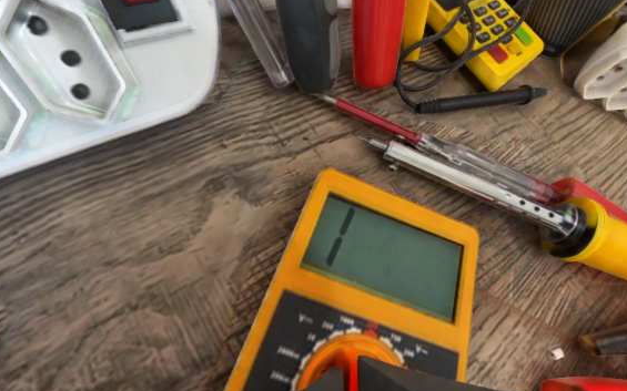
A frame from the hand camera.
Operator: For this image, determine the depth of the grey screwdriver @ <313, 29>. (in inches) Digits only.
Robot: 4.4
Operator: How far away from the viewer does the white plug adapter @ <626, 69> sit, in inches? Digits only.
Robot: 6.8
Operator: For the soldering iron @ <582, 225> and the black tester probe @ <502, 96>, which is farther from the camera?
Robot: black tester probe
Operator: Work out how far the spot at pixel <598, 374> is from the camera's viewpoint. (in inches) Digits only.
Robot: 4.8
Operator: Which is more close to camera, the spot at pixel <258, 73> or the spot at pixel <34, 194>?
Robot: spot at pixel <34, 194>
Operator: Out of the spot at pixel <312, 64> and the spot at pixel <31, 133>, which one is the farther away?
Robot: spot at pixel <312, 64>
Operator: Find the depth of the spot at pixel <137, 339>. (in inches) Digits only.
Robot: 3.8
